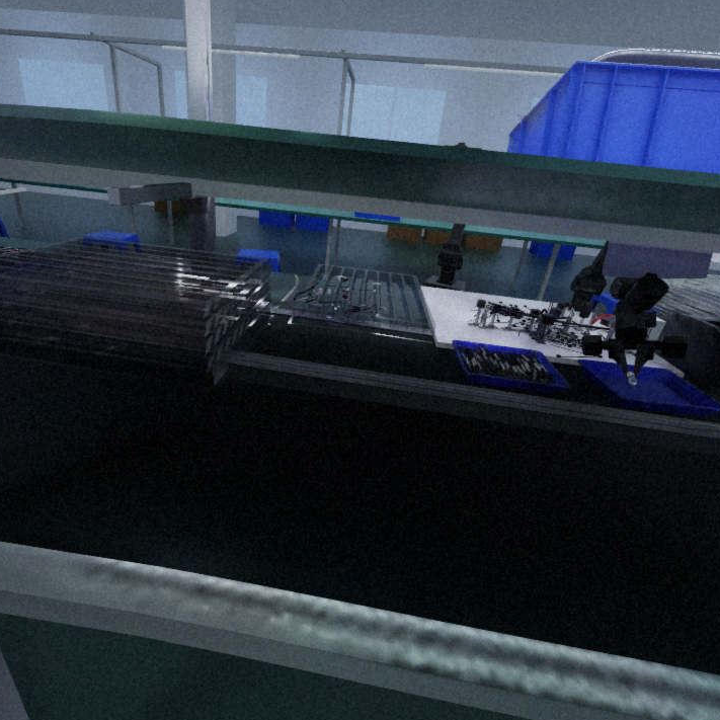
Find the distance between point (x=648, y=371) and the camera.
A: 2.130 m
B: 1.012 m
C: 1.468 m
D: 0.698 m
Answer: B: 1.012 m
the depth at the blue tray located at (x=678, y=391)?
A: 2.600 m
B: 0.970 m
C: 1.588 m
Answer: B: 0.970 m
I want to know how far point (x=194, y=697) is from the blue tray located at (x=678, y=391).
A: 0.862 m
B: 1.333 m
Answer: B: 1.333 m
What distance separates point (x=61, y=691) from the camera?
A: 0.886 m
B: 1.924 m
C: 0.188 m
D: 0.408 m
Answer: A: 0.886 m
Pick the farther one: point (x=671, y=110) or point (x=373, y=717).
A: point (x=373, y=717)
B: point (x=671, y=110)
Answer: A: point (x=373, y=717)
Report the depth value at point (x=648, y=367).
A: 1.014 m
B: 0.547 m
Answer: A: 1.014 m
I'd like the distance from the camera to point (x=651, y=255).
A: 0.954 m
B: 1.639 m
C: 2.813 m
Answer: A: 0.954 m
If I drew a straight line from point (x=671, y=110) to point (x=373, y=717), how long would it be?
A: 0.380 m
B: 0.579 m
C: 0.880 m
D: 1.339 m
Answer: D: 1.339 m
